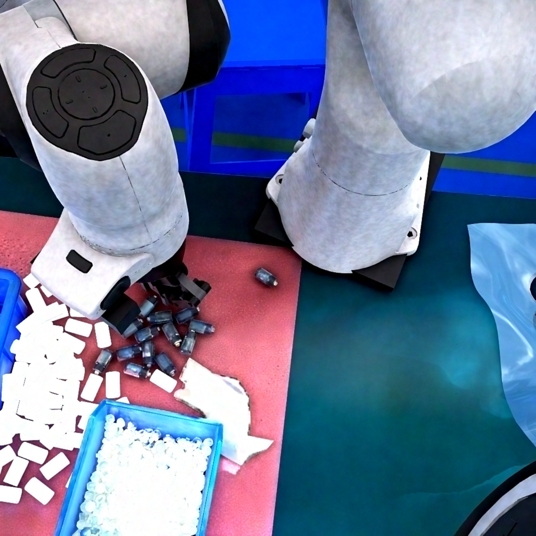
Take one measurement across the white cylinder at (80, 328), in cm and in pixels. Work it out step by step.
Actual span ≈ 2.7 cm
Opposite edges: (65, 324), (91, 331)
Apparent span = √((91 - 65)² + (331 - 324)²) = 27 px
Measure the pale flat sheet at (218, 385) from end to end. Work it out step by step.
Actual span ≈ 7.9 cm
Opposite edges: (184, 364), (250, 404)
Apparent span = √((250 - 184)² + (404 - 364)²) = 77 px
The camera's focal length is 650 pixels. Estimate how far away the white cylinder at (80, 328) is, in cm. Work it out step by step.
Depth = focal length × actual span / apparent span = 650 × 2.7 / 27 = 65.0 cm
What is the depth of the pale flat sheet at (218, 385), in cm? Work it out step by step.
Depth = focal length × actual span / apparent span = 650 × 7.9 / 77 = 66.7 cm
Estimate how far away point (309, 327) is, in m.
0.703
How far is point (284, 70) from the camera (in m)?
1.270
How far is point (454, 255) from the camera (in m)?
0.755
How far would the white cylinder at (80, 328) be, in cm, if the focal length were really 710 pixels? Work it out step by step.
Depth = focal length × actual span / apparent span = 710 × 2.7 / 27 = 71.0 cm
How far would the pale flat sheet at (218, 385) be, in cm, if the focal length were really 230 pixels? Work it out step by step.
Depth = focal length × actual span / apparent span = 230 × 7.9 / 77 = 23.6 cm
